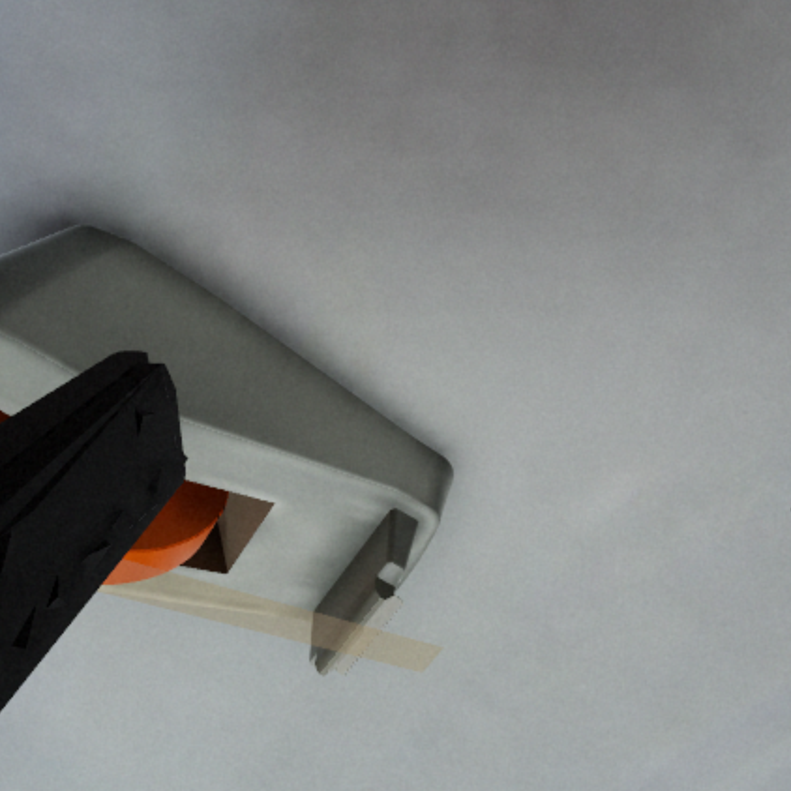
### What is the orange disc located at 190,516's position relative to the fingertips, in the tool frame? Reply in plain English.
62 mm left, 47 mm down and 47 mm forward to reach the orange disc located at 190,516.

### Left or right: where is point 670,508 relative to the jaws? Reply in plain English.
Looks like right.

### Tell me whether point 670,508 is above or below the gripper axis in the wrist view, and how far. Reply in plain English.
A correction of 75 mm down.

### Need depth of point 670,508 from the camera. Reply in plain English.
It's roughly 186 mm from the lens.

